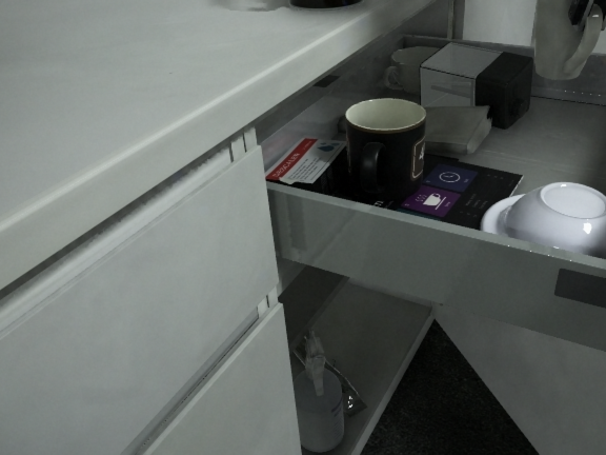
**Question:** Quick one: depth of the black mug near 371,154? Round it. Write numbers in words.
**Answer:** Sixty centimetres

**Question:** Quick one: depth of the clear container near 450,66? Round it. Write numbers in words.
**Answer:** Eighty-three centimetres

**Question:** Quick one: depth of the point at 402,276? Round it. Write numbers in words.
**Answer:** Fifty-six centimetres

**Question:** Quick one: depth of the point at 546,398? Round it. Write numbers in words.
**Answer:** Ninety-five centimetres

